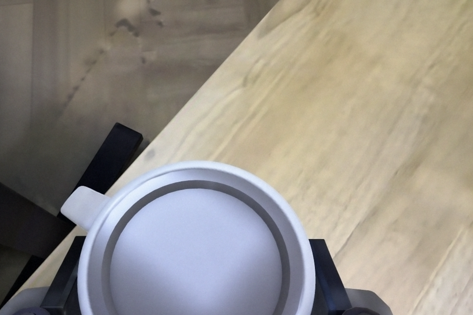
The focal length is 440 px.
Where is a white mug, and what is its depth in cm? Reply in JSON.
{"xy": [228, 302], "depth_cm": 12.3}
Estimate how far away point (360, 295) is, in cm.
13.2
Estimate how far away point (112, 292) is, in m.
0.125
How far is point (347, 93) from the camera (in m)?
0.305
